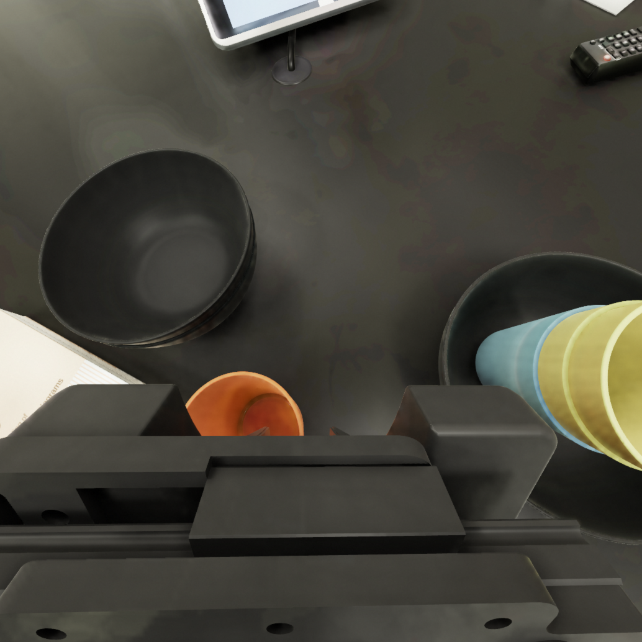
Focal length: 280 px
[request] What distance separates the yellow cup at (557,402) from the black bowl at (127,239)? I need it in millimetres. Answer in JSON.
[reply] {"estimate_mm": 354}
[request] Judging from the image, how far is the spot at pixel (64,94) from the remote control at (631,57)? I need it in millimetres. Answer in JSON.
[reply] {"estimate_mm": 712}
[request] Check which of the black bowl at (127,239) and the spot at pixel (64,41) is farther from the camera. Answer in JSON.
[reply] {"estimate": "spot at pixel (64,41)"}
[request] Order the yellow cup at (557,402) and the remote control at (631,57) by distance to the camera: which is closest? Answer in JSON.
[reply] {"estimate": "yellow cup"}
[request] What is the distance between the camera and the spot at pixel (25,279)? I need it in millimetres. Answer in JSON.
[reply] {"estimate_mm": 301}
